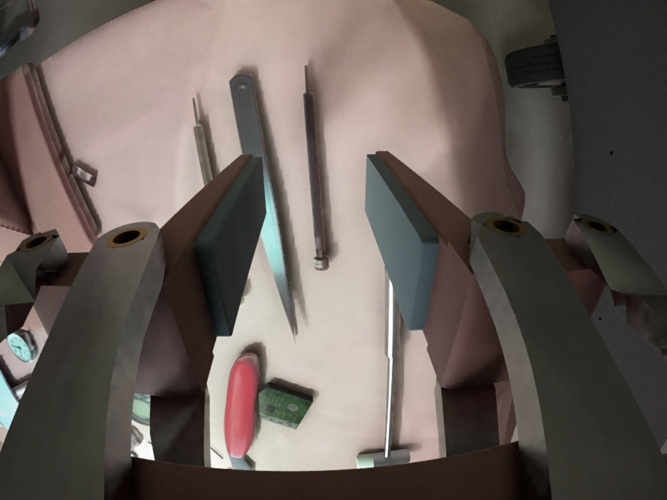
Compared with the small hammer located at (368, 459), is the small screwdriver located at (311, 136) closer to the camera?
yes
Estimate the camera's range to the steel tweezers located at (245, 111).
In this image, the depth of the steel tweezers located at (245, 111) is roughly 12.2 cm.
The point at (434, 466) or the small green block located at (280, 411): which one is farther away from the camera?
Of the point at (434, 466) and the small green block located at (280, 411), the more distant from the viewpoint is the small green block located at (280, 411).
